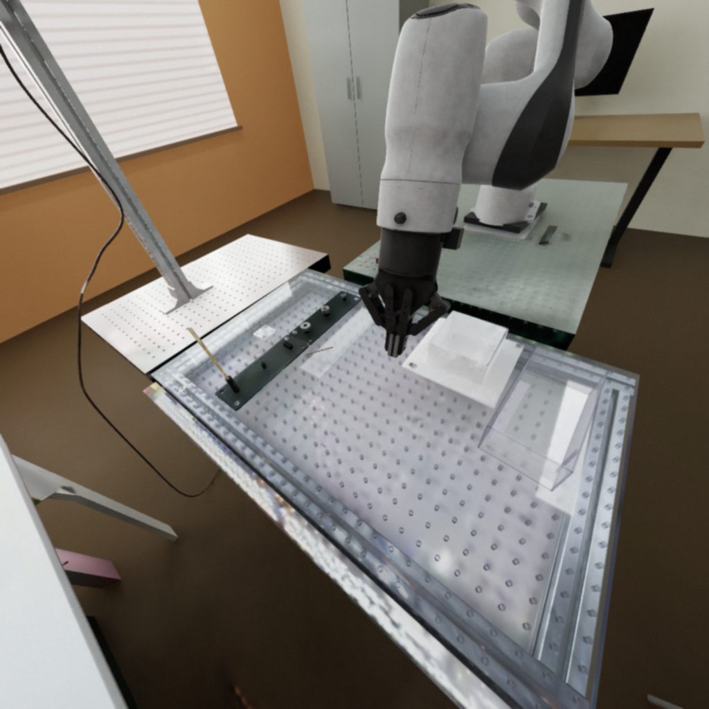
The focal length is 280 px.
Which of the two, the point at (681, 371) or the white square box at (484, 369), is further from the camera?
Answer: the point at (681, 371)
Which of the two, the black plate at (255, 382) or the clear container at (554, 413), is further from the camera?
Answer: the black plate
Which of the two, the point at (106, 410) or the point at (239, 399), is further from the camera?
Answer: the point at (106, 410)
